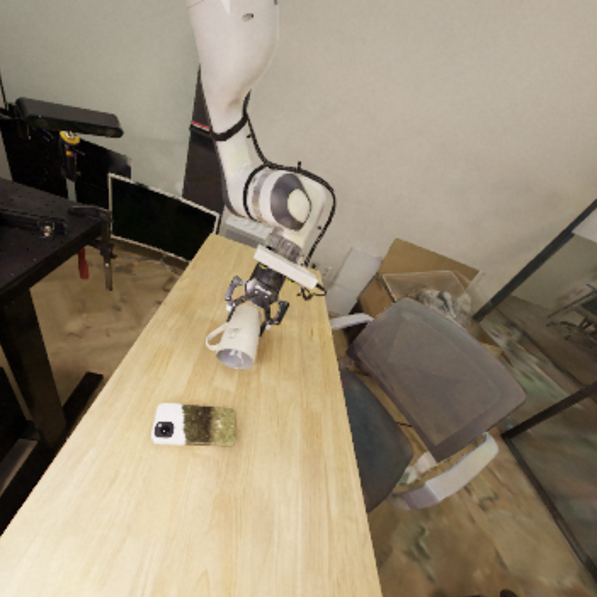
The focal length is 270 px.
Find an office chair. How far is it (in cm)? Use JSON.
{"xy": [407, 366], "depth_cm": 96.5}
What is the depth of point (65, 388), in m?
1.135
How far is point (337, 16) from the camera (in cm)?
136.5
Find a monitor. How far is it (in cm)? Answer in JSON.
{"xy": [136, 221], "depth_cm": 186.3}
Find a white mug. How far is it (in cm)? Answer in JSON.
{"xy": [244, 334], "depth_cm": 55.8}
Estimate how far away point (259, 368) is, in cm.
65.1
